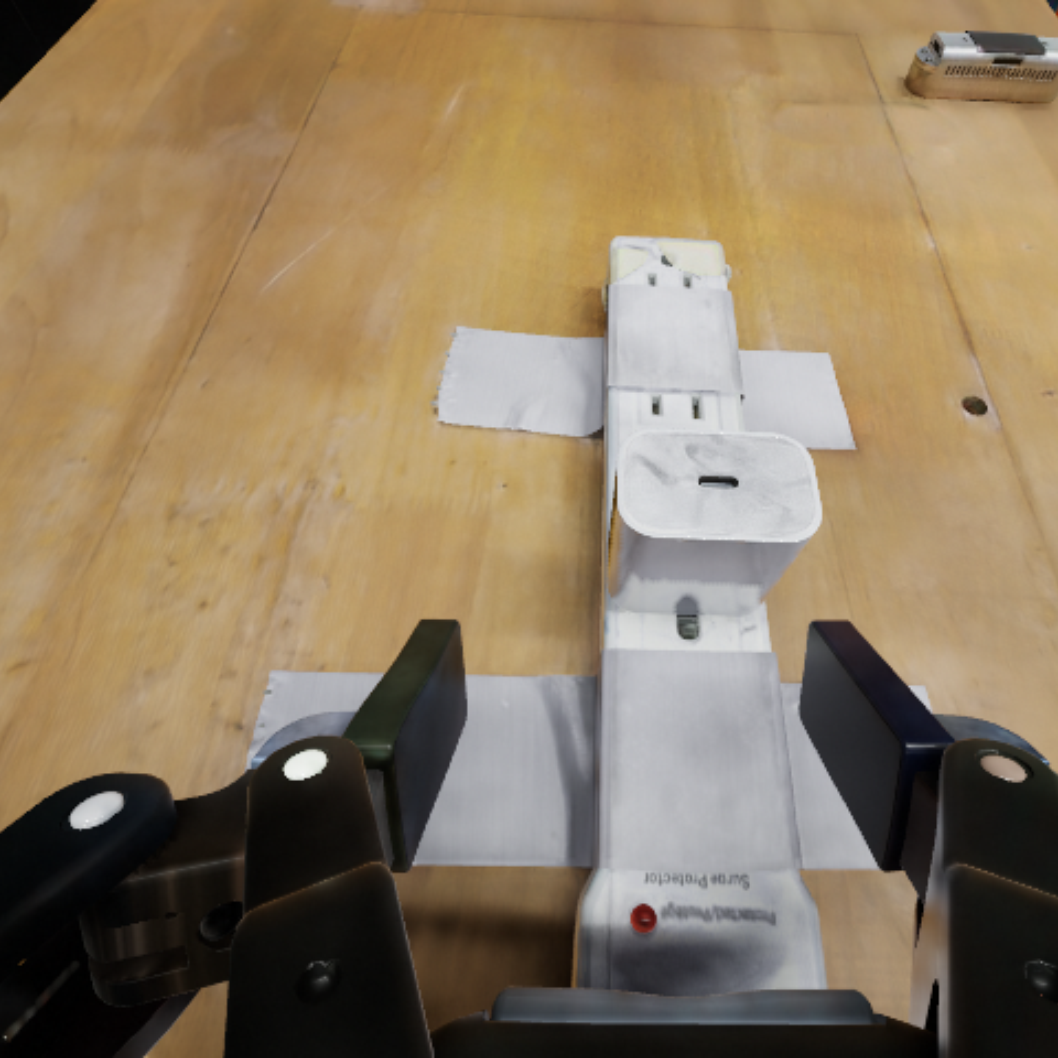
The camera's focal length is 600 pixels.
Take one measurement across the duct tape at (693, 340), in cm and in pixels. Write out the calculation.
Real span ≈ 15.0 cm
Edge pixels: (445, 352), (833, 371)
Apparent span = √((833 − 445)² + (371 − 352)²) = 388 px
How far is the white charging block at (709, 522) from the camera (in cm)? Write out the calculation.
Real span ≈ 4.1 cm
Edge pixels: (610, 519), (817, 527)
Apparent span = √((817 − 610)² + (527 − 519)²) = 207 px
Distance from the camera = focal length × real span / apparent span = 600 × 4.1 / 207 = 11.9 cm
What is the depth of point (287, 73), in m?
0.324
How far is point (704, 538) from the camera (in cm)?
11.7
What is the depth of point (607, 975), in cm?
11.8
